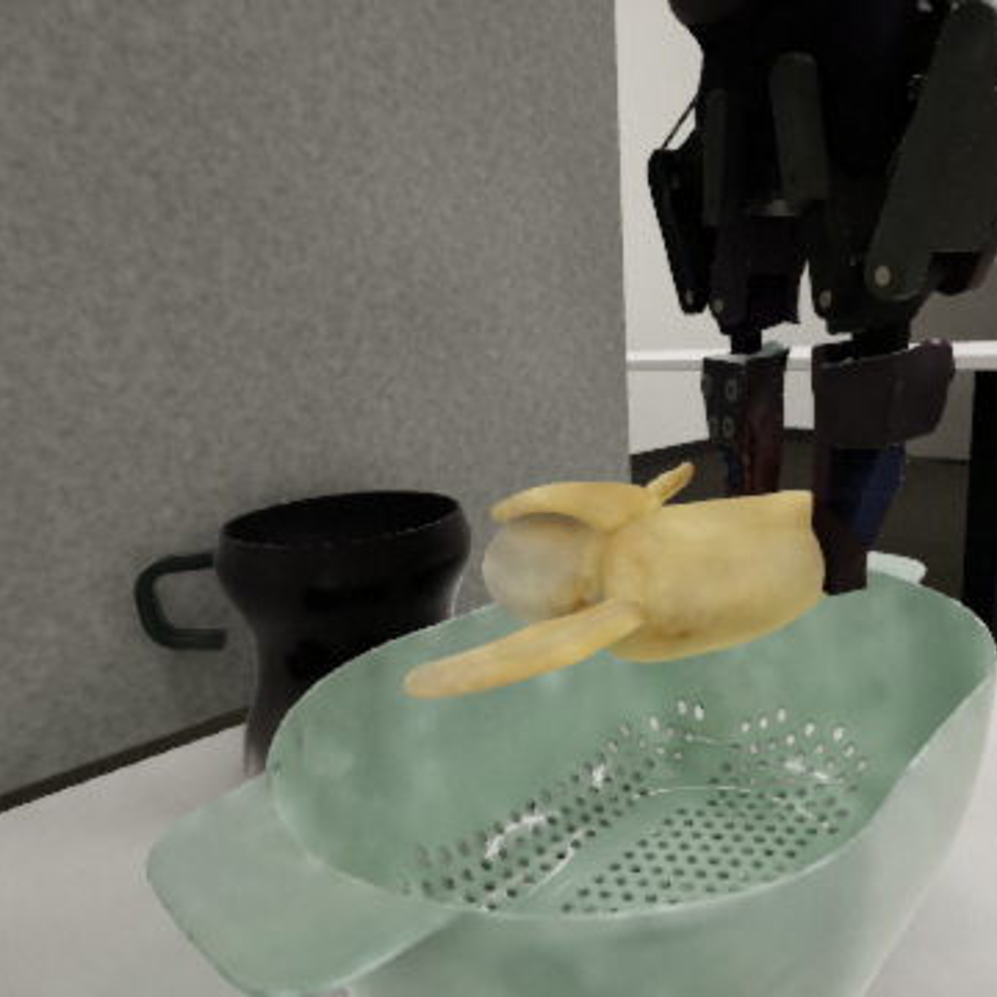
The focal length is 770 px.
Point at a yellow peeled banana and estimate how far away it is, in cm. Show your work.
Position in the image: (704, 577)
Endpoints: (590, 482), (619, 656)
Apparent span = √((619 − 590)² + (656 − 482)²) = 176 px
Physical span ≈ 4.8 cm
Depth = focal length × physical span ÷ apparent span = 770 × 4.8 ÷ 176 = 21.0 cm
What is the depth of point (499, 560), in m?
0.23
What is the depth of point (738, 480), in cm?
25.0
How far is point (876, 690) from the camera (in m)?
0.33
